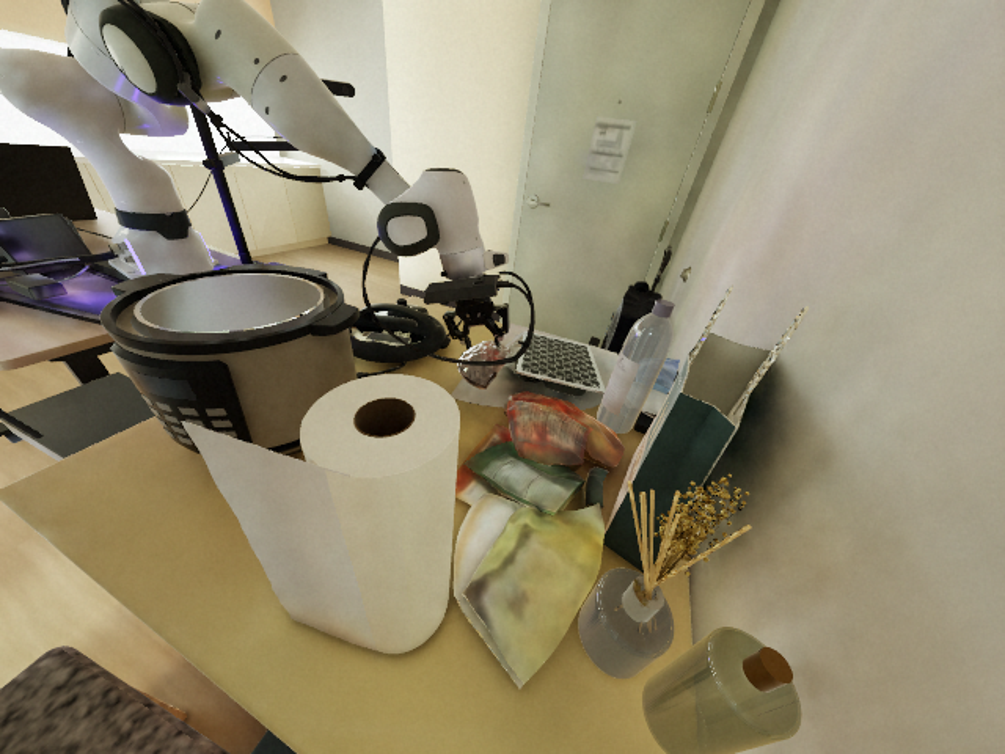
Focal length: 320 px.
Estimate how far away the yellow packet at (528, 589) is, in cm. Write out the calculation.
True size ≈ 18.2 cm
Edge pixels: (496, 642), (577, 510)
Size in pixels = sqrt((577 - 496)^2 + (642 - 510)^2) = 155 px
Depth = focal length * true size / size in pixels = 320 * 18.2 / 155 = 37.6 cm
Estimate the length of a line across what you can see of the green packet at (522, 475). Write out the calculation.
True size ≈ 17.8 cm
Edge pixels: (475, 454), (572, 498)
Size in pixels = sqrt((572 - 475)^2 + (498 - 454)^2) = 107 px
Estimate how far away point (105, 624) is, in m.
0.883
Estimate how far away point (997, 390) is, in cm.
18.5
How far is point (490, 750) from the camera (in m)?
0.293
